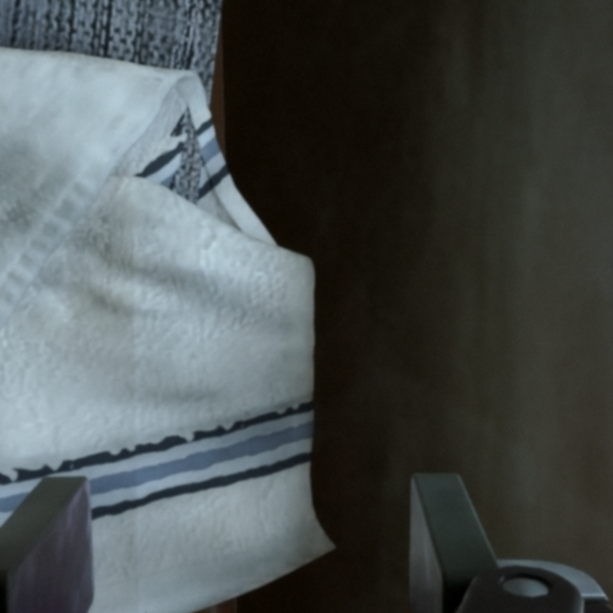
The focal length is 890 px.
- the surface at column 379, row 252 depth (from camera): 13.5 inches
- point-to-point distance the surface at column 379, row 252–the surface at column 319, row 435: 4.5 inches
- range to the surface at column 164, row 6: 8.8 inches
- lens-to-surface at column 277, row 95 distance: 18.5 inches
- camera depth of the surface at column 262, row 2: 19.4 inches
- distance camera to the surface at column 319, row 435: 16.6 inches
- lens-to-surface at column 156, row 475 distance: 9.2 inches
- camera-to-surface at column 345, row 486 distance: 15.3 inches
